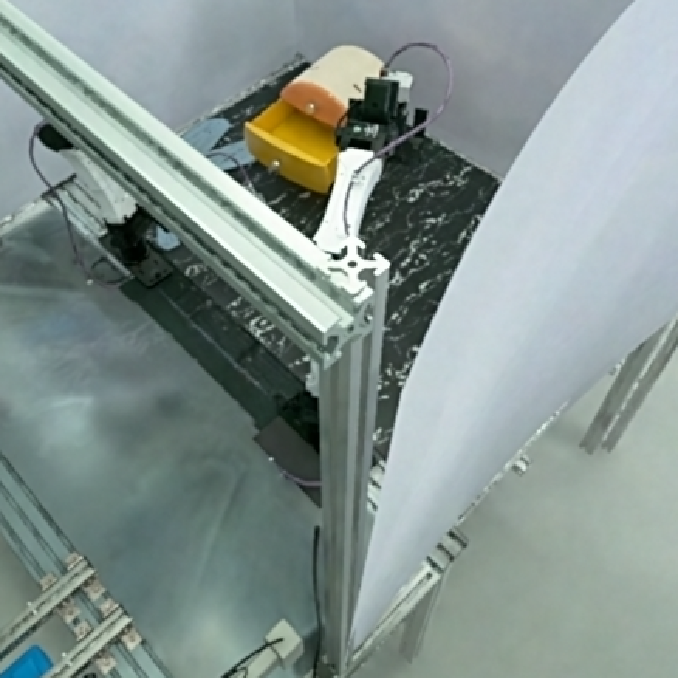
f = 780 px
In camera coordinates, the spot at pixel x=347, y=206 has a depth of 1.13 m.
The estimated depth of the spot at pixel x=62, y=324 from the camera is 1.61 m.
The distance from the camera to the spot at pixel x=231, y=558 is 1.35 m.
In the depth comparison of the spot at pixel x=51, y=347 and the spot at pixel x=37, y=624, the closer one is the spot at pixel x=37, y=624.
The depth of the spot at pixel x=262, y=451 is 1.46 m.
